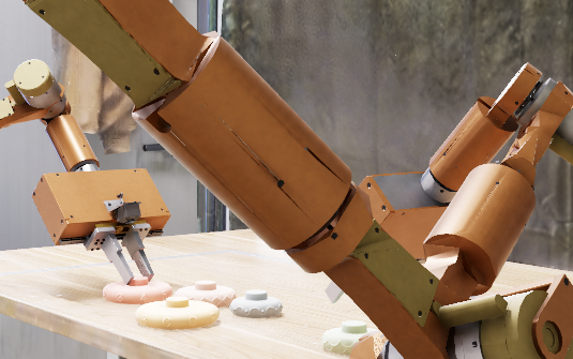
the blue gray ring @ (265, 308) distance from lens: 135 cm.
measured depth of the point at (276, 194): 65 cm.
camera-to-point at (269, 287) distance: 156 cm.
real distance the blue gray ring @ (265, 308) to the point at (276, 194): 72 cm.
